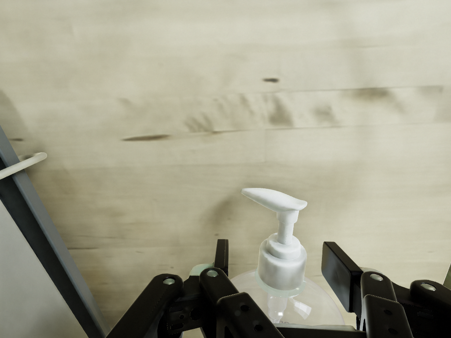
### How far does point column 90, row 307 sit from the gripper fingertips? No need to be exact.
5 inches away.

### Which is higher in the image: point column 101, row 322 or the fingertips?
In the image, the fingertips appear higher than point column 101, row 322.

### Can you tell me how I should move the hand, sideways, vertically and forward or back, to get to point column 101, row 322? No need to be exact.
5 inches left, 3 inches down and 0 inches forward to get there.

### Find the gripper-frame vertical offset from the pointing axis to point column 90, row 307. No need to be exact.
The up/down move of the end effector in its own frame that lines it up with point column 90, row 307 is 2 inches down.

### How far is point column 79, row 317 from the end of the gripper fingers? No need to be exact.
Looks like 6 inches.

